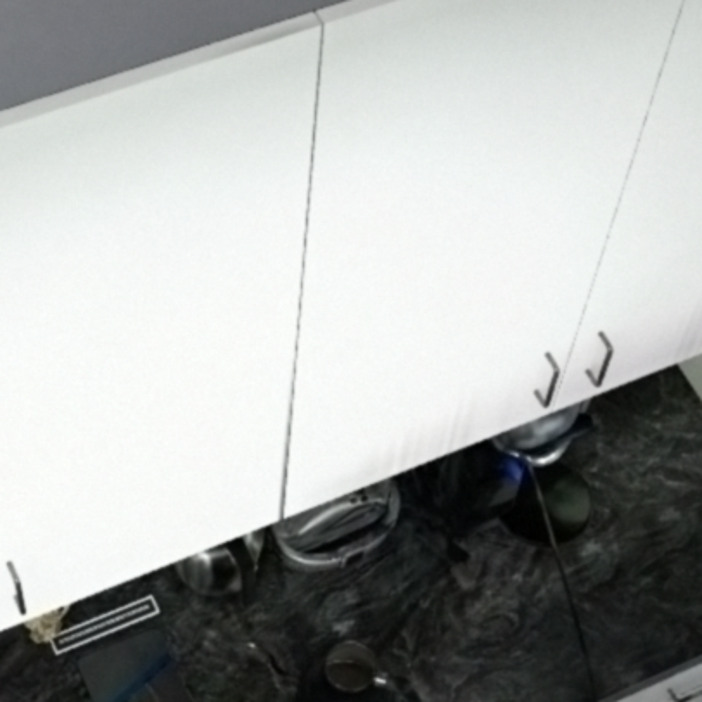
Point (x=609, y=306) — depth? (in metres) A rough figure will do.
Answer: Approximately 2.4 meters
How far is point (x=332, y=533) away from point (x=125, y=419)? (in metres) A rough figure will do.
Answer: Approximately 0.9 meters
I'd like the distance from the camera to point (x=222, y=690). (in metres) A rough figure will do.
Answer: Approximately 2.8 meters
